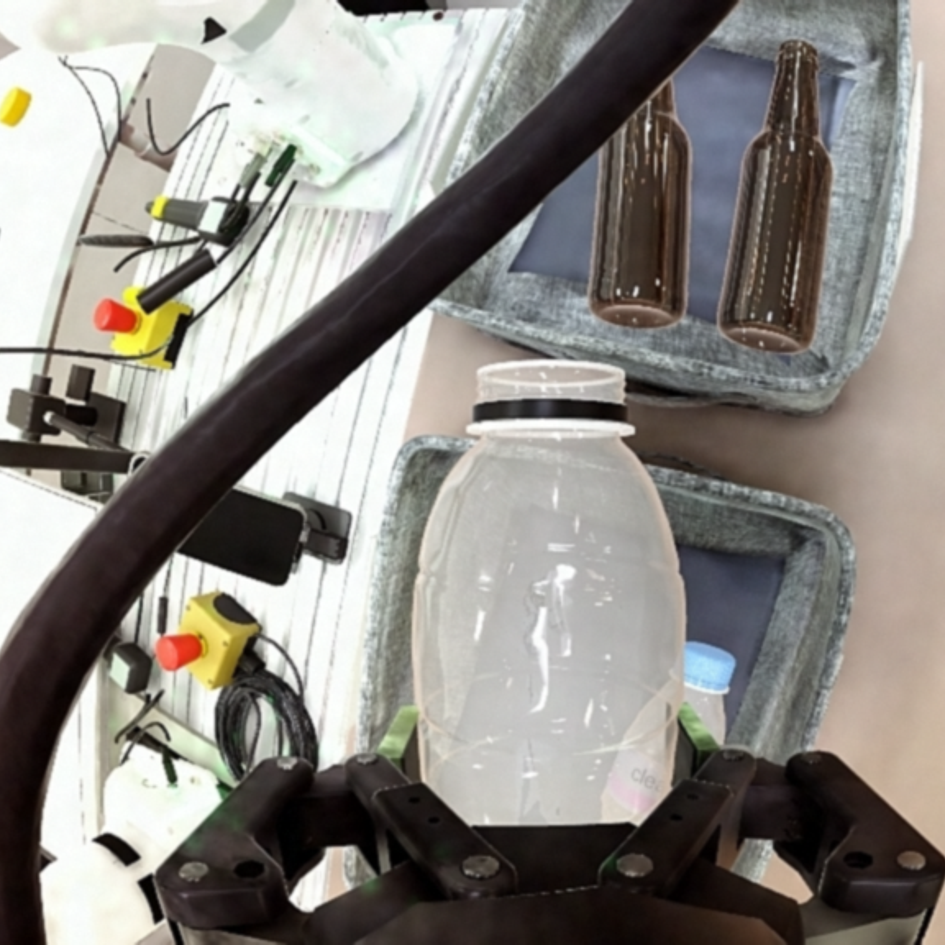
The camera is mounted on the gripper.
Question: How far would my fingertips travel in a straight line to get to the brown glass bottle seen at (652, 145) (inches)?
Answer: Approximately 11.0 inches

Question: How far would my fingertips travel in a straight line to get to the phone stand seen at (315, 534) (inches)?
Answer: Approximately 16.0 inches

